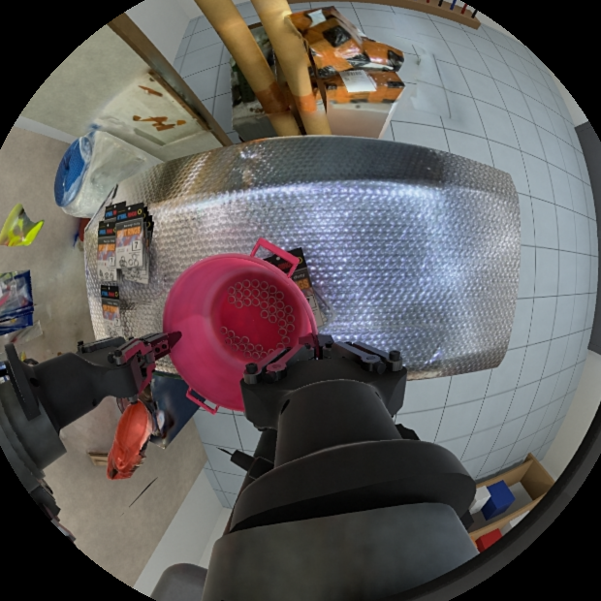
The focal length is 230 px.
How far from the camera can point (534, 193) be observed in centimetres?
79.7

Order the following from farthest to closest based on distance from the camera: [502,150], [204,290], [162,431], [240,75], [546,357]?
1. [546,357]
2. [502,150]
3. [162,431]
4. [240,75]
5. [204,290]

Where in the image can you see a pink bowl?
(196, 358)

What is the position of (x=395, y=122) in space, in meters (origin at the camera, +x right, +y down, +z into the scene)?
(0.481, -0.897, 0.859)

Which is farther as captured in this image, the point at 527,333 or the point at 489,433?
the point at 489,433

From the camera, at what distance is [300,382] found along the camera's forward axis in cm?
11.4

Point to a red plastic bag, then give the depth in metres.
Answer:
[128, 431], 0.547 metres

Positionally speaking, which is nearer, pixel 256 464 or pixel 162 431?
pixel 256 464

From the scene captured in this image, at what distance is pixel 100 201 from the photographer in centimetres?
38.7

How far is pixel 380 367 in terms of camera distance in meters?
0.113

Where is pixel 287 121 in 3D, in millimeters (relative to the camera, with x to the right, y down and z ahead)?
(-41, -543, 559)

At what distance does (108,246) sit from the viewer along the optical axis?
1.049ft

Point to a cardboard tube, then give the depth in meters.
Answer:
[262,82], 0.418 meters

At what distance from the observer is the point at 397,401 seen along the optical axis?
0.110 m

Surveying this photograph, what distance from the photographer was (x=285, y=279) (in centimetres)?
19.8

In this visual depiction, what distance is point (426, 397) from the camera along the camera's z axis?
1091 mm

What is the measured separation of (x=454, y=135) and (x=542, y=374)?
1.744 m

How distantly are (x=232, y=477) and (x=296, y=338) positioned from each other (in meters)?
1.766

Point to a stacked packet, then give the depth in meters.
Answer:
(133,230), 0.311 meters

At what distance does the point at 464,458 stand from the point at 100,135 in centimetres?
250.8

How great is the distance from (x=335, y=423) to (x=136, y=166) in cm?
71.4
